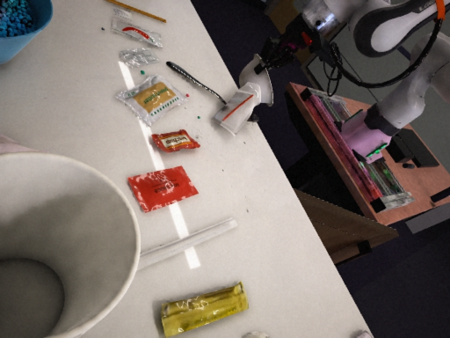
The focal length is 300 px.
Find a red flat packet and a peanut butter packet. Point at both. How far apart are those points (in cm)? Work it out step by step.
Red flat packet: pixel (162, 187), depth ≈ 37.3 cm
Peanut butter packet: pixel (148, 101), depth ≈ 44.2 cm
Gap in the image plane ≈ 12.6 cm
Depth gap = 44.2 - 37.3 = 6.9 cm
Distance = √(gap in the image plane² + depth gap²) = √(12.6² + 6.9²) = 14.4 cm
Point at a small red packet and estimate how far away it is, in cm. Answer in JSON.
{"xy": [172, 142], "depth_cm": 42.2}
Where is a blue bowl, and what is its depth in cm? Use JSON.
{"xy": [41, 17], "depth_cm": 35.5}
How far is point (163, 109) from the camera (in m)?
0.456
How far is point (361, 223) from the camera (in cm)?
70.5
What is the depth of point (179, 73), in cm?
53.5
